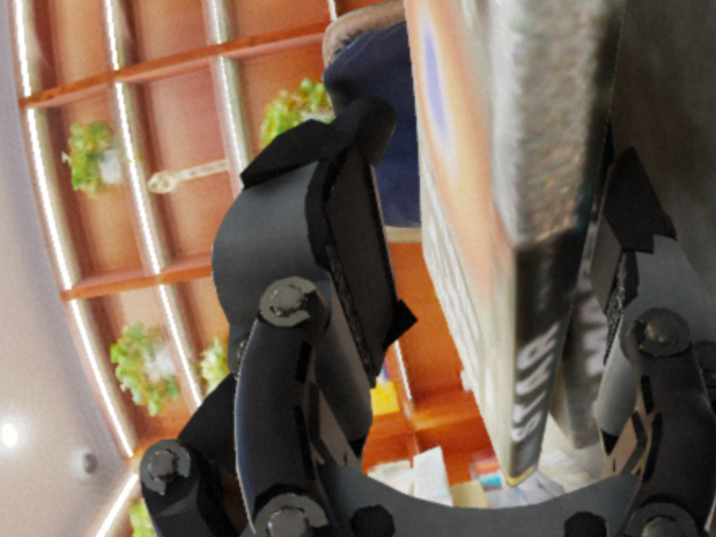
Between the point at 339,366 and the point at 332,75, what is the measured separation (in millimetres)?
765

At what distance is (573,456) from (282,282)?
0.269 metres

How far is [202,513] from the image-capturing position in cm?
7.8

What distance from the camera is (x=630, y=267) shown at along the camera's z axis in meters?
0.095

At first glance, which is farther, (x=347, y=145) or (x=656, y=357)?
(x=347, y=145)

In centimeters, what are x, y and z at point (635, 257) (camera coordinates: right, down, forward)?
(5.0, -0.1, 9.6)

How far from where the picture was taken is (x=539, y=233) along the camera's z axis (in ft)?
0.384

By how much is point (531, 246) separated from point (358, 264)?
3.8 cm

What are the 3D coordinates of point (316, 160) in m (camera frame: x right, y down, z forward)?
(-0.007, -0.018, 0.093)

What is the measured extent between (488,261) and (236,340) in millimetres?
86

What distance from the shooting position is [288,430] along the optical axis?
0.071 meters

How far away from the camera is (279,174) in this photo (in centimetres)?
9.3

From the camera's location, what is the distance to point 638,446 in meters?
0.067

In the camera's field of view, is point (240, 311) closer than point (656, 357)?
No

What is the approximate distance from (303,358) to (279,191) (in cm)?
2.8

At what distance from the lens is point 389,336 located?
5.13 inches

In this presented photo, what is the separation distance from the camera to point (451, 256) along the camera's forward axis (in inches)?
9.82

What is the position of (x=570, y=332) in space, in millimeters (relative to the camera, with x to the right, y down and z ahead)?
(64, 21, 167)

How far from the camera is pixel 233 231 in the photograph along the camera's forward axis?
0.090m
